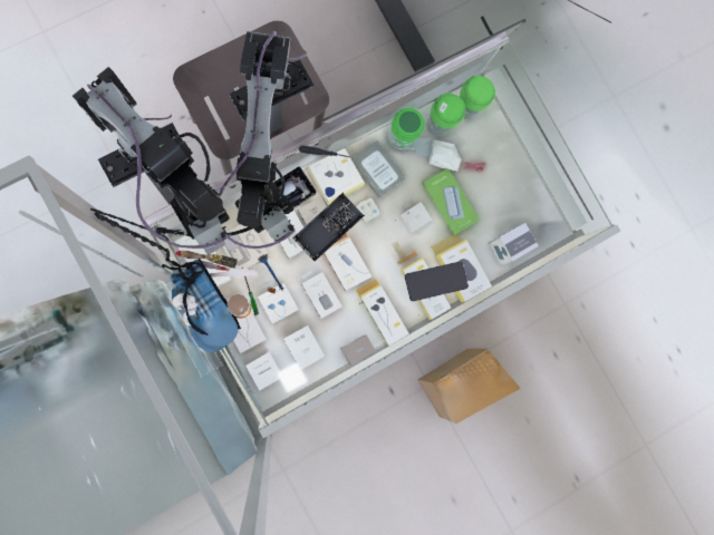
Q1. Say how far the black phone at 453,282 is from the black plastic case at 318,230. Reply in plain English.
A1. The straight-line distance between the black phone at 453,282 and the black plastic case at 318,230 is 0.38 m.

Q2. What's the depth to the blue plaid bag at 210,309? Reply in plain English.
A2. Relative to the camera, the blue plaid bag at 210,309 sits at a depth of 1.78 m.

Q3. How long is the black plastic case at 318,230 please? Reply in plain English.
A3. The maximum extent of the black plastic case at 318,230 is roughly 0.18 m.

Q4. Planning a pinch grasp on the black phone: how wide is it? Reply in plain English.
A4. Edge to edge, the black phone spans 0.07 m.

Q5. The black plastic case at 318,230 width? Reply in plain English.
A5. Width-wise, the black plastic case at 318,230 comes in at 0.08 m.

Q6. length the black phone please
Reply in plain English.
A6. The estimate for the length of the black phone is 0.16 m.

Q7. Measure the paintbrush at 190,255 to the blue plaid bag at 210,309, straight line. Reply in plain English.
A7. distance from the paintbrush at 190,255 to the blue plaid bag at 210,309 is roughly 0.15 m

